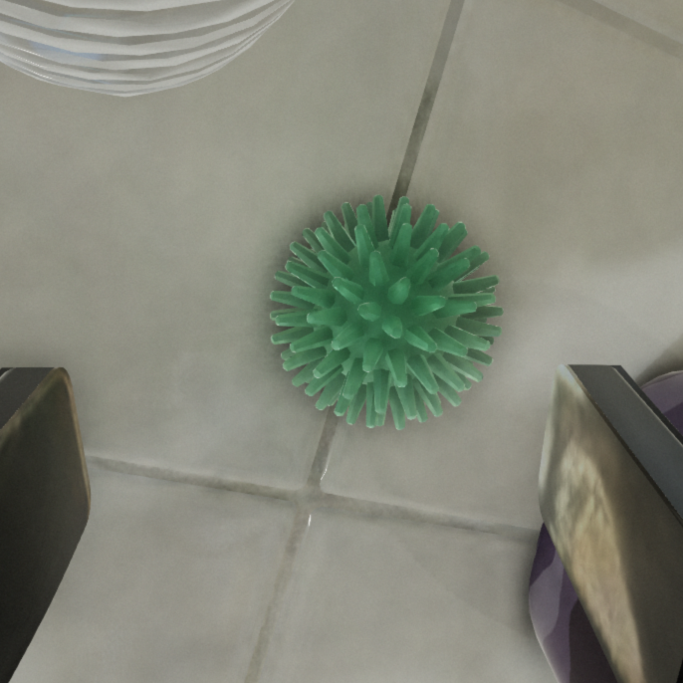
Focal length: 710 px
[INFO] camera depth of point x=349, y=317: 11.3 centimetres
[INFO] the small green spiky ball at x=376, y=283 distance from lens: 11.1 centimetres
[INFO] distance point x=247, y=304 to the small green spiky ball at x=376, y=283: 3.4 centimetres
[INFO] closer to viewer point x=591, y=415 vs point x=499, y=272: point x=591, y=415
